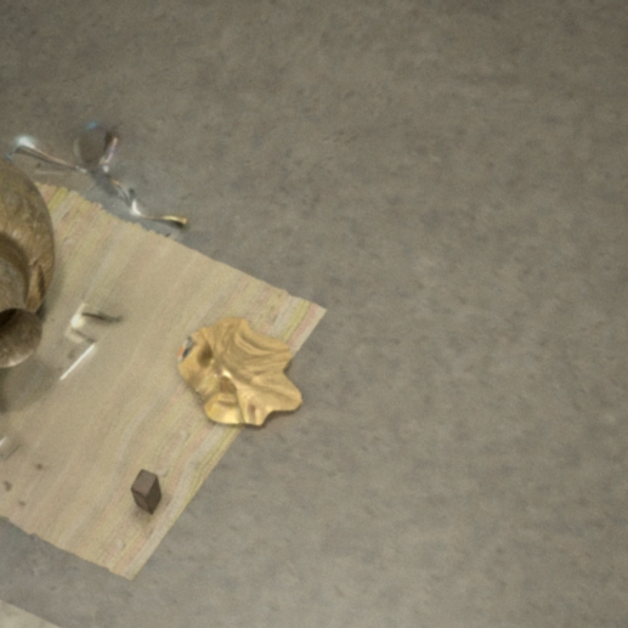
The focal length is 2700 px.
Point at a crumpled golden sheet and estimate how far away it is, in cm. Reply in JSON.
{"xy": [254, 374], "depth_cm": 396.3}
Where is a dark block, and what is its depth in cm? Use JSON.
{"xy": [152, 497], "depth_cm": 386.8}
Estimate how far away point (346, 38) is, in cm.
434.3
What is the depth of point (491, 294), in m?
4.075
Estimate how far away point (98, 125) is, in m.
4.274
